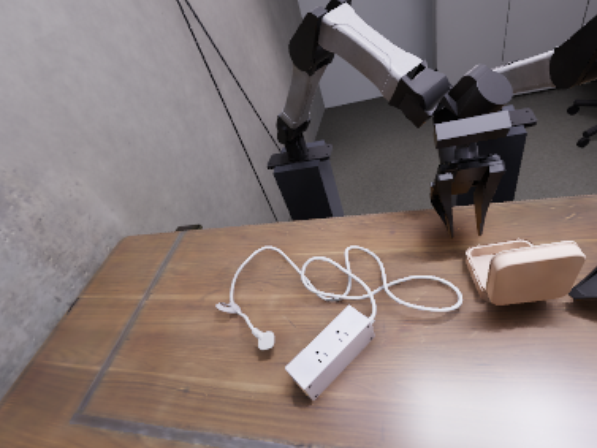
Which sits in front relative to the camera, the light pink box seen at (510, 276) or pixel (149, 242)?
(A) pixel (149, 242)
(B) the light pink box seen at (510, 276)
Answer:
(B) the light pink box seen at (510, 276)
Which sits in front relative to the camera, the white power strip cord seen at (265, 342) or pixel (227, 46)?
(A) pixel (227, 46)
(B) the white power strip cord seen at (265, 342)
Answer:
(B) the white power strip cord seen at (265, 342)
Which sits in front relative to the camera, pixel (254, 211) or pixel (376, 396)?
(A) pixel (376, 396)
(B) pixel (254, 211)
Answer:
(A) pixel (376, 396)
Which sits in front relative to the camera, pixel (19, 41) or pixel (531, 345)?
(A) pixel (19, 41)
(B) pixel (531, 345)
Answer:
(B) pixel (531, 345)
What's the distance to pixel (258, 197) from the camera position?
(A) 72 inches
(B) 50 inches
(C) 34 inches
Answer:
(A) 72 inches
